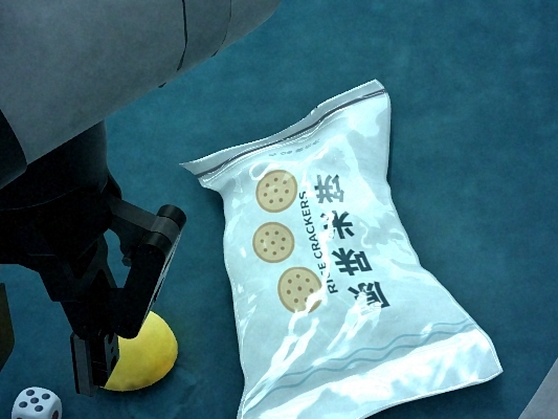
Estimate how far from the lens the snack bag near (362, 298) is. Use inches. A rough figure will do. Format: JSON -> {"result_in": 41}
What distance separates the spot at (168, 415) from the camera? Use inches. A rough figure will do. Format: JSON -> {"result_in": 40}
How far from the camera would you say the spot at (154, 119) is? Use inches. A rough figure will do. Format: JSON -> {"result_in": 46}
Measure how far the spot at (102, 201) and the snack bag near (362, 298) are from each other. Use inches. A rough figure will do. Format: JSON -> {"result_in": 7}
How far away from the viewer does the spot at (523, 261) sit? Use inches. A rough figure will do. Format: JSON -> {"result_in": 43}
